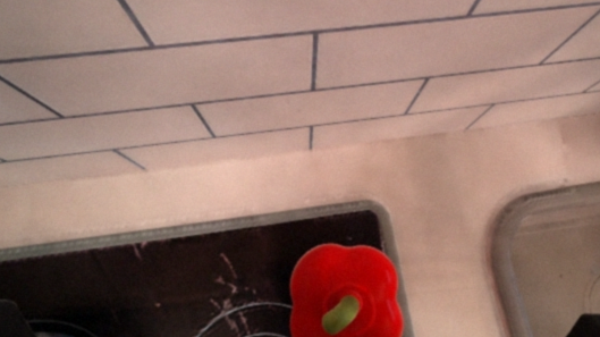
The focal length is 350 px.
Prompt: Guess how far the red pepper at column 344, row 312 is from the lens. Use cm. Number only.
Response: 11.7

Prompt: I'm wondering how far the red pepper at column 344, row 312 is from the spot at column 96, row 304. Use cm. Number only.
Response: 14.1

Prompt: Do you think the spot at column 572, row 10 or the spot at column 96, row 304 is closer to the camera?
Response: spot at column 572, row 10

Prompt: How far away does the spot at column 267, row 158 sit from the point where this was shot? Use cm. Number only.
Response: 21.3

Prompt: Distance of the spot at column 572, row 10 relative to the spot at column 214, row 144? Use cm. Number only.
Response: 16.2

